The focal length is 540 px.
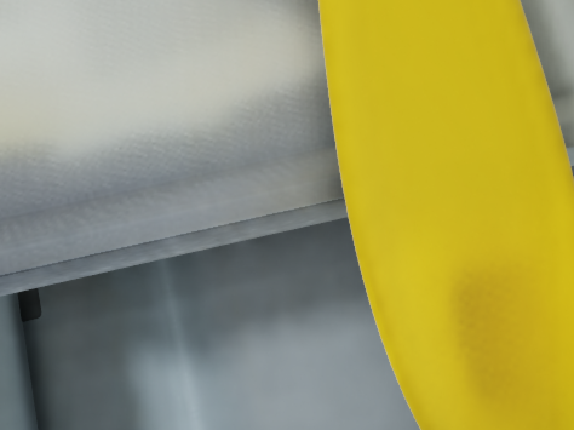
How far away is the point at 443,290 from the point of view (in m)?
0.047

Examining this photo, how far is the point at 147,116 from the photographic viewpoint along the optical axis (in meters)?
0.073

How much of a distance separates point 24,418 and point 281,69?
0.085 meters

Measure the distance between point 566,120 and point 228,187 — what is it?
43 mm

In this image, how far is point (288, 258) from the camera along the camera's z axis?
0.388 ft

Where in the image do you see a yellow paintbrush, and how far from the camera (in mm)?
(455, 217), 48 mm

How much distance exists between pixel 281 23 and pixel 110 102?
0.025m

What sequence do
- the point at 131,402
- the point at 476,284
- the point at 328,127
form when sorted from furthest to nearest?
the point at 131,402 > the point at 328,127 > the point at 476,284

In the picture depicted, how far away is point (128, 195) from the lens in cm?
7.0

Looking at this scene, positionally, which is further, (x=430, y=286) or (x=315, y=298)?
(x=315, y=298)

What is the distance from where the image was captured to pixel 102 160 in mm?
71

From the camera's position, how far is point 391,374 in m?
0.111

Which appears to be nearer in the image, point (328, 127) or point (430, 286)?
point (430, 286)

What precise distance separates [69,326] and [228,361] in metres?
0.035

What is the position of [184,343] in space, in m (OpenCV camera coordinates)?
(-0.021, 0.027, 0.115)

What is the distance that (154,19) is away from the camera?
7.6 cm

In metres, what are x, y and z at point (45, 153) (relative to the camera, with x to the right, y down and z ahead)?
(-0.031, -0.008, 0.072)

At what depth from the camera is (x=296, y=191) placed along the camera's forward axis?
6.5 centimetres
